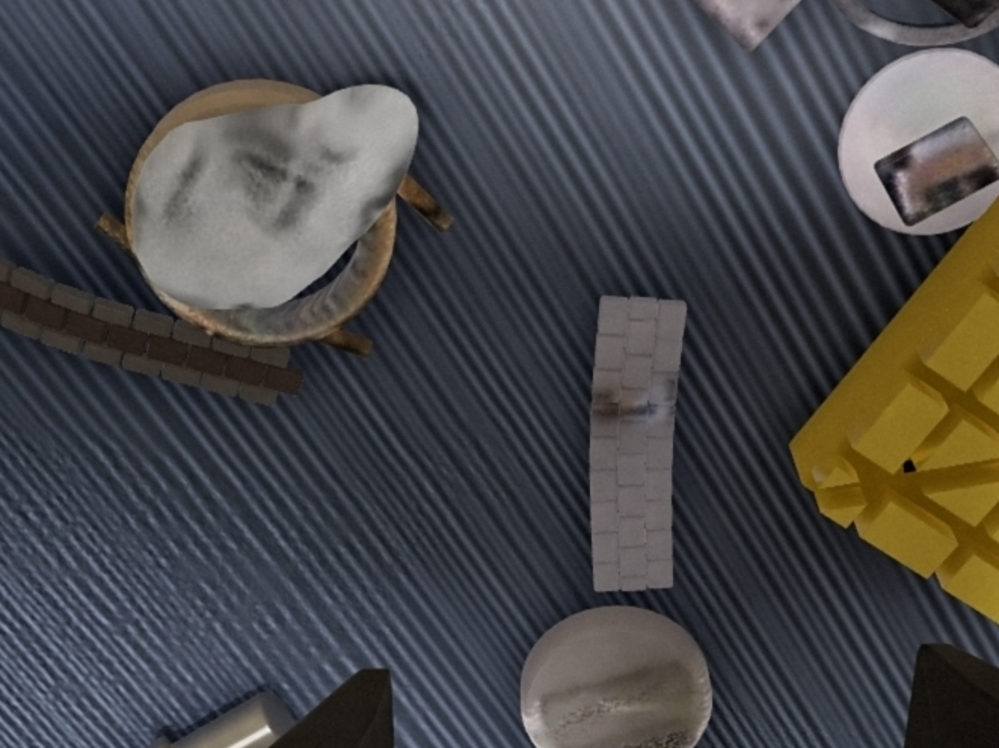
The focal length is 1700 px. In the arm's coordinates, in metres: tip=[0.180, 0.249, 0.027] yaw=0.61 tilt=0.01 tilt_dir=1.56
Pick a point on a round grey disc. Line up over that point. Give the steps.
Round grey disc: pixel (614, 661)
Where the gripper would land: (596, 286)
Gap right in the picture: about 0.004 m
Gap up in the picture: about -0.061 m
Picture right, in the arm's axes = (cos(yaw), sin(yaw)) = (cos(0.61), sin(0.61)) = (0.820, 0.573)
Picture up, in the arm's axes = (-sin(yaw), cos(yaw)) = (-0.573, 0.820)
Move = gap right * picture right + gap up * picture up = 0.004 * (0.820, 0.573) + (-0.061) * (-0.573, 0.820) = (0.038, -0.048) m
Goal = tip + move = (0.180, 0.249) + (0.038, -0.048) = (0.218, 0.201) m
Length of the move = sqrt(0.038^2 + (-0.048)^2) = 0.061 m
Lined up to begin with (within 0.02 m)? 0.061 >= 0.02, so no
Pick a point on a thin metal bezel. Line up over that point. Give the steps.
Thin metal bezel: pixel (877, 26)
Where the gripper would land: (596, 286)
Gap right in the picture: about 0.037 m
Gap up in the picture: about 0.040 m
Picture right, in the arm's axes = (cos(yaw), sin(yaw)) = (cos(0.61), sin(0.61)) = (0.820, 0.573)
Picture up, in the arm's axes = (-sin(yaw), cos(yaw)) = (-0.573, 0.820)
Move = gap right * picture right + gap up * picture up = 0.037 * (0.820, 0.573) + 0.040 * (-0.573, 0.820) = (0.007, 0.054) m
Goal = tip + move = (0.180, 0.249) + (0.007, 0.054) = (0.187, 0.303) m
Length of the move = sqrt(0.007^2 + 0.054^2) = 0.054 m
Lined up to begin with (within 0.02 m)? 0.054 >= 0.02, so no
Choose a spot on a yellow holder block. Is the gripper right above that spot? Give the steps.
Yellow holder block: pixel (943, 468)
Where the gripper would land: (596, 286)
Gap right in the picture: about 0.052 m
Gap up in the picture: about -0.023 m
Picture right, in the arm's axes = (cos(yaw), sin(yaw)) = (cos(0.61), sin(0.61)) = (0.820, 0.573)
Picture up, in the arm's axes = (-sin(yaw), cos(yaw)) = (-0.573, 0.820)
Move = gap right * picture right + gap up * picture up = 0.052 * (0.820, 0.573) + (-0.023) * (-0.573, 0.820) = (0.056, 0.011) m
Goal = tip + move = (0.180, 0.249) + (0.056, 0.011) = (0.236, 0.260) m
Length of the move = sqrt(0.056^2 + 0.011^2) = 0.057 m
Lined up (within 0.02 m)? 0.057 >= 0.02, so no
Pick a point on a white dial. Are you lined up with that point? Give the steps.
White dial: pixel (937, 83)
Where the gripper would land: (596, 286)
Gap right in the picture: about 0.048 m
Gap up in the picture: about 0.031 m
Picture right, in the arm's axes = (cos(yaw), sin(yaw)) = (cos(0.61), sin(0.61)) = (0.820, 0.573)
Picture up, in the arm's axes = (-sin(yaw), cos(yaw)) = (-0.573, 0.820)
Move = gap right * picture right + gap up * picture up = 0.048 * (0.820, 0.573) + 0.031 * (-0.573, 0.820) = (0.022, 0.053) m
Goal = tip + move = (0.180, 0.249) + (0.022, 0.053) = (0.202, 0.302) m
Length of the move = sqrt(0.022^2 + 0.053^2) = 0.057 m
Lined up (within 0.02 m)? 0.057 >= 0.02, so no
